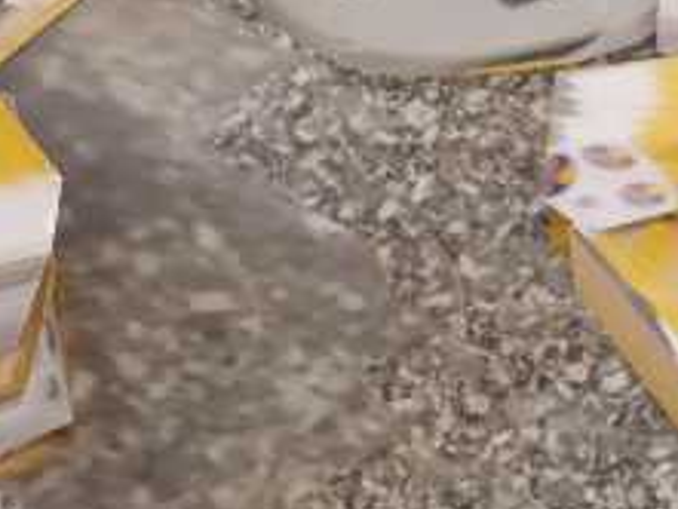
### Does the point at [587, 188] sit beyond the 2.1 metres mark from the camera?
no

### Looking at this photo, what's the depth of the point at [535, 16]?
1.69 metres

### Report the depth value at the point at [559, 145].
1.52 metres

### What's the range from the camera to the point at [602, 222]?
1.53 metres

